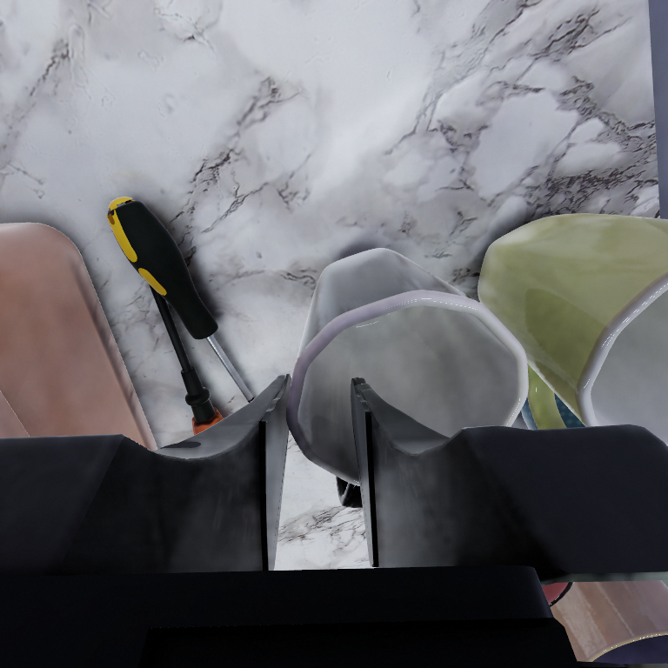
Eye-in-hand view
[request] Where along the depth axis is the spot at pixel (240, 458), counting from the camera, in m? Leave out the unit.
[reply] 0.072
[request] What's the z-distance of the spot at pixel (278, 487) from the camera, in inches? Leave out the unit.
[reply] 4.5
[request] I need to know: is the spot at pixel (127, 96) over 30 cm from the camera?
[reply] Nope.
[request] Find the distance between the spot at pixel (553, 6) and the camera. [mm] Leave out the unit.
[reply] 150
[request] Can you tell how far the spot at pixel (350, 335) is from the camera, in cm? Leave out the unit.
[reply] 20.8
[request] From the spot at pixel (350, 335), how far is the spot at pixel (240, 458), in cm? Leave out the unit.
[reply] 14.2
